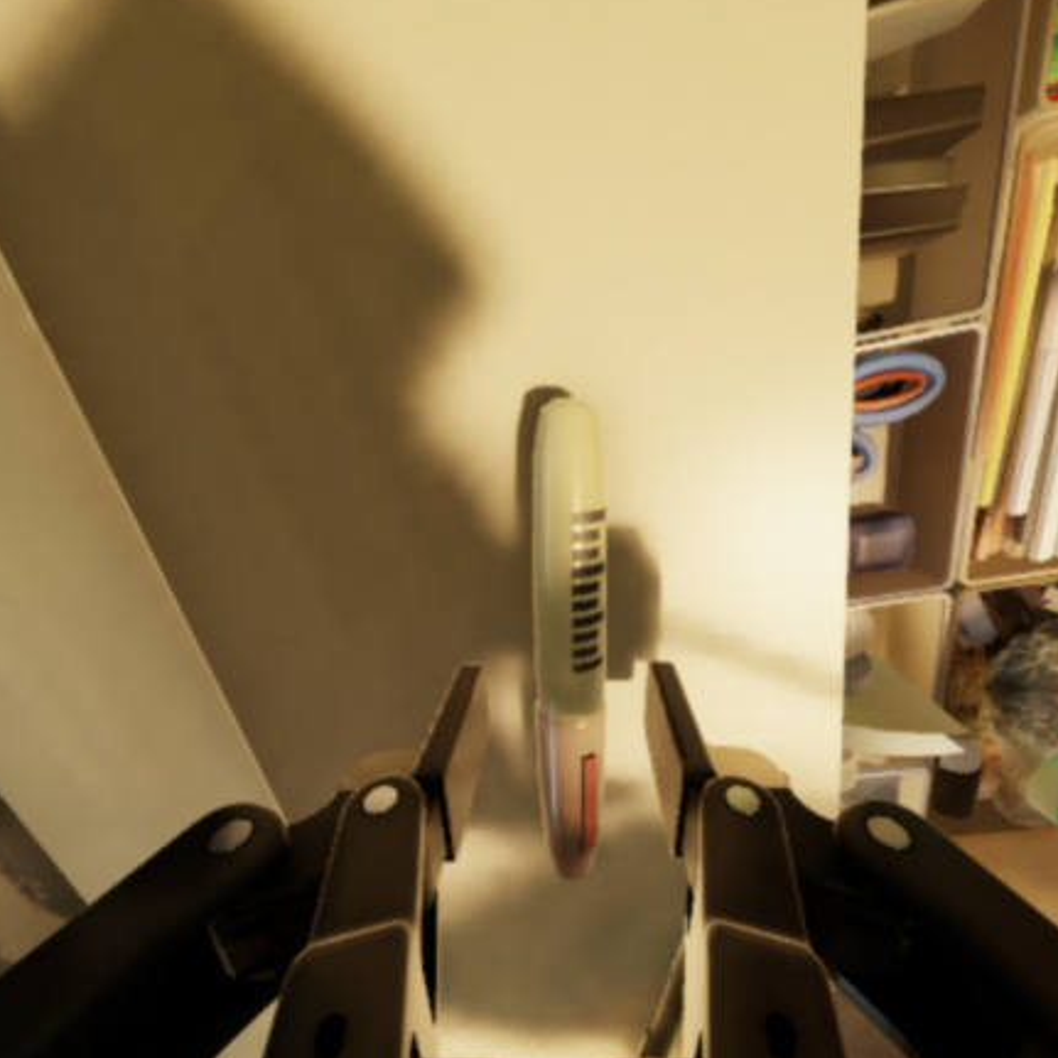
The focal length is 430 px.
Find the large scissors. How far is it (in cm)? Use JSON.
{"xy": [882, 371], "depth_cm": 24.7}
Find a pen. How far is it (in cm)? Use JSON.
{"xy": [1029, 521], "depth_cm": 26.6}
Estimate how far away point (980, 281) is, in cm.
21.9
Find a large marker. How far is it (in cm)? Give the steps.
Location: (570, 661)
Edge pixels: (569, 398), (569, 723)
Size in pixels = 723 - 398 = 325 px
Real size ~ 7.8 cm
Distance = focal length * real size / size in pixels = 430 * 7.8 / 325 = 10.3 cm
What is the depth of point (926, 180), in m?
0.21
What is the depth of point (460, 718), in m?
0.09
